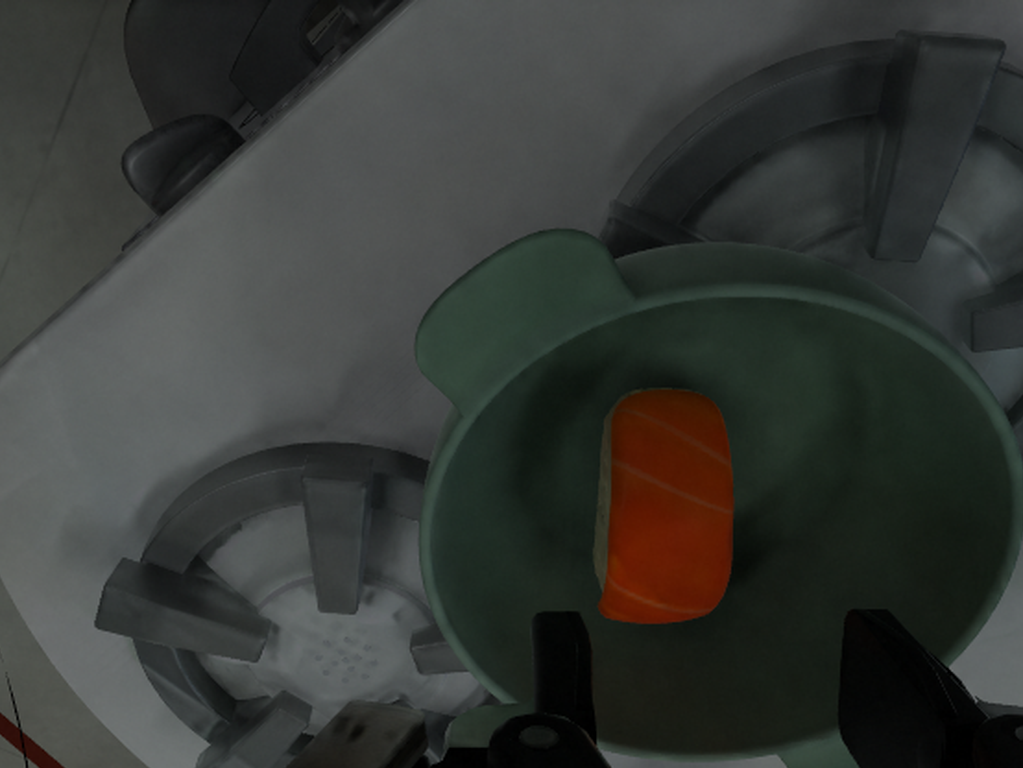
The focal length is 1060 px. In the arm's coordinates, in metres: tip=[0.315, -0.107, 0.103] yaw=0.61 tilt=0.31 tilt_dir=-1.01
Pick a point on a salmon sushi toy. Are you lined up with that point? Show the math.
Salmon sushi toy: pixel (667, 480)
Where the gripper would land: (659, 439)
Gap right in the picture ≈ 0.001 m
Gap up in the picture ≈ -0.007 m
Picture right, in the arm's axes = (cos(yaw), sin(yaw)) = (cos(0.61), sin(0.61)) = (0.820, 0.573)
Picture up, in the arm's axes = (-sin(yaw), cos(yaw)) = (-0.573, 0.820)
Move = gap right × picture right + gap up × picture up = 0.001 × (0.820, 0.573) + (-0.007) × (-0.573, 0.820) = (0.005, -0.005) m
New position = tip + move = (0.315, -0.107) + (0.005, -0.005) = (0.320, -0.112) m
Distance to move = √(0.005² + (-0.005)²) = 0.007 m
Lined up (within 0.02 m)? 0.007 < 0.02, so yes
